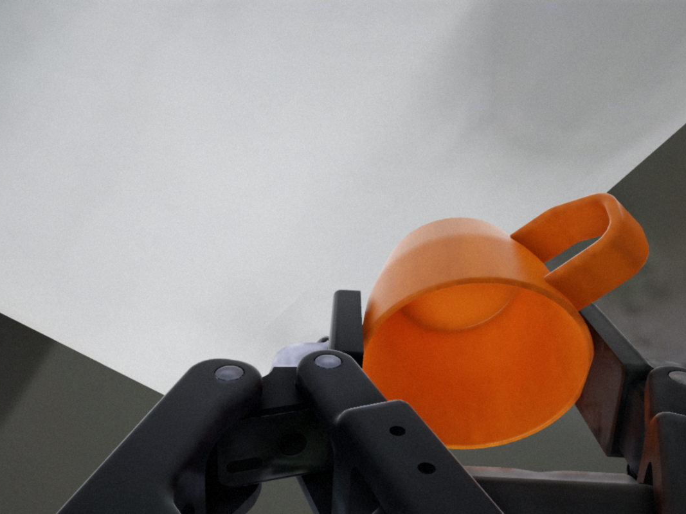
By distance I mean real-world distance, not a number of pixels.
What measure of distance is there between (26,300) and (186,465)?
25.7 cm

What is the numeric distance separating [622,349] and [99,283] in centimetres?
24.5

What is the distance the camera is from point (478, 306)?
0.19m

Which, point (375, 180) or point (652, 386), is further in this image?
point (375, 180)

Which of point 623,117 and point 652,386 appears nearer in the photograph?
point 652,386

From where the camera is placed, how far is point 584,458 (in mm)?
1496

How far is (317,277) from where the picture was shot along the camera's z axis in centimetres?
30.3

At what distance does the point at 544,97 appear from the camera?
0.828 ft

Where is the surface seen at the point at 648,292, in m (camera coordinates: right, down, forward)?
(0.583, 0.068, 1.224)

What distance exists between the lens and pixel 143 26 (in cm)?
23.9

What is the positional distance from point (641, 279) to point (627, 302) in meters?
0.06

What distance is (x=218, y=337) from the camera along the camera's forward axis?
12.80 inches

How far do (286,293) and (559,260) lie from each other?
976 mm

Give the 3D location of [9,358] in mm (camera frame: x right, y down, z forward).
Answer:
(-705, 214, 1347)

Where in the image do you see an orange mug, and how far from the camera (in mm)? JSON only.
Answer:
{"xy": [433, 339], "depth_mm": 189}

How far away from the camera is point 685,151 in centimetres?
106.0

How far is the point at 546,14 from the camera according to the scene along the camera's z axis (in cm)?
23.5

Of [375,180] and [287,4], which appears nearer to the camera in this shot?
[287,4]
